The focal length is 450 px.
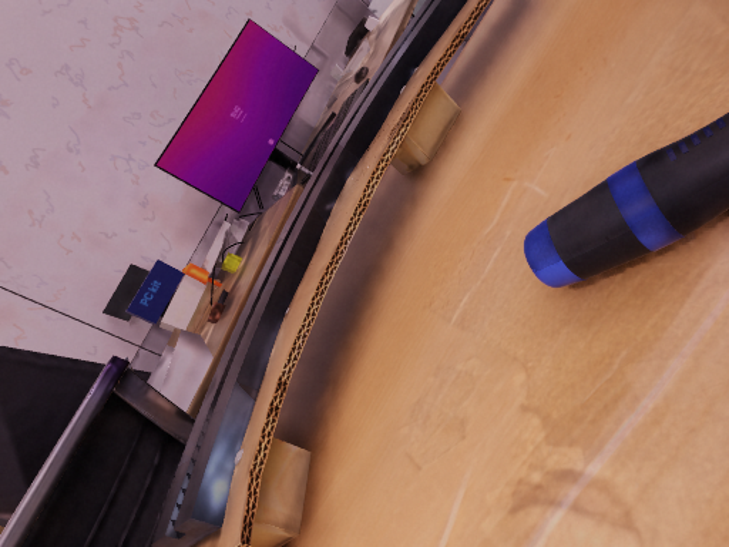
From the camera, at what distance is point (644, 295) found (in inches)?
7.16

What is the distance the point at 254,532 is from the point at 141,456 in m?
0.334

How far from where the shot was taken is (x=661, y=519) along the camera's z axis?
14.0 cm

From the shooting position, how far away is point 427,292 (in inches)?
12.35

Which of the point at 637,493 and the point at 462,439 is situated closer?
the point at 637,493

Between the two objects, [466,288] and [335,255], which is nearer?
[466,288]

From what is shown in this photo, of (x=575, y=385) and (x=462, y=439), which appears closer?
(x=575, y=385)

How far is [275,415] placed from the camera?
303 mm

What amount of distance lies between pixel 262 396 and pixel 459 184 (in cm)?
22.0

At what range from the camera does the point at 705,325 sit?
0.158 meters

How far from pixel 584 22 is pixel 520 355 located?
260mm

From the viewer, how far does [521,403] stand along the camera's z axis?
0.669ft

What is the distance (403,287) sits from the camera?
34.6 centimetres

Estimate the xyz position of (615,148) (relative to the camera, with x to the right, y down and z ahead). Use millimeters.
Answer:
(132, -66, 236)

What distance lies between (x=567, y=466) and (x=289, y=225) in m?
0.323

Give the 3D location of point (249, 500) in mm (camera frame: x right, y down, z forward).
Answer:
(-68, 134, 264)

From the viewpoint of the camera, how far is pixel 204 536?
0.930 ft
